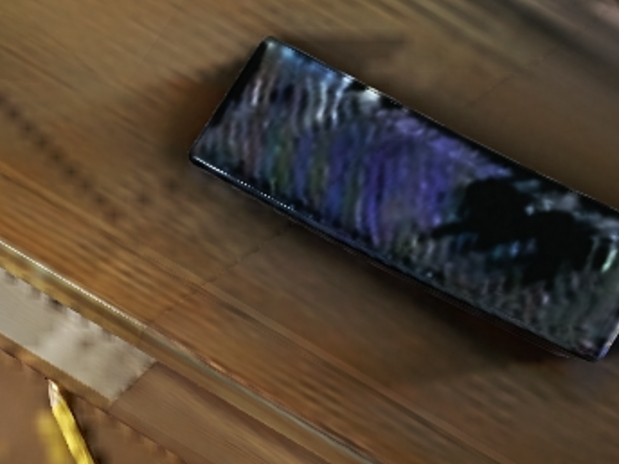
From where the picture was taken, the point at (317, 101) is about 7.2 ft away.
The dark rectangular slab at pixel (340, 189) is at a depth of 7.2 ft.
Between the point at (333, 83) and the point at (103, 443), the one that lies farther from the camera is the point at (103, 443).
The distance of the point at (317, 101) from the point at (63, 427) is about 1.5 ft.
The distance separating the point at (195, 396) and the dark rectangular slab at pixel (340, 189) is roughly 0.4 ft.
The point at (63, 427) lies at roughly 8.5 ft from the camera.
